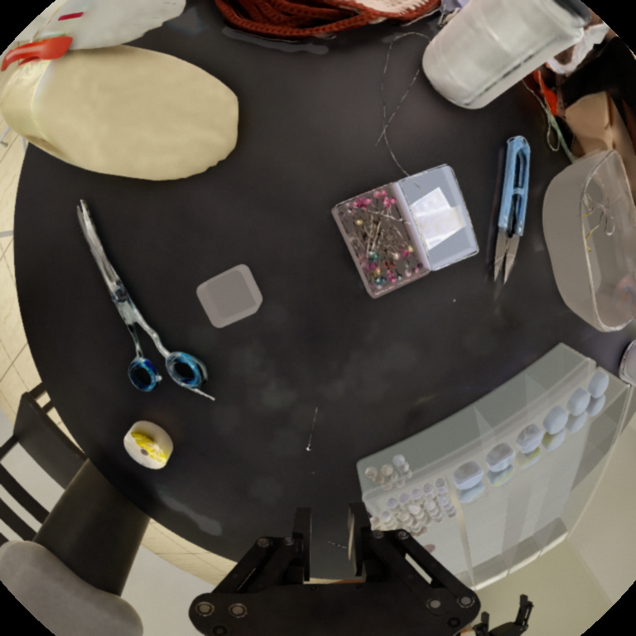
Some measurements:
**Question:** What's the camera's distance to the scissors at (120, 302)?
**Answer:** 156 millimeters

**Question:** Distance from camera: which is greater, the large clear compartment case at (453, 432) or the spot at (166, 83)?
**Answer:** the large clear compartment case at (453, 432)

**Question:** From the camera's viewpoint, is the spot at (297, 580) closer in than the blue thread snips at (517, 229)? Write 1 for yes and 0 for no.
**Answer:** 1

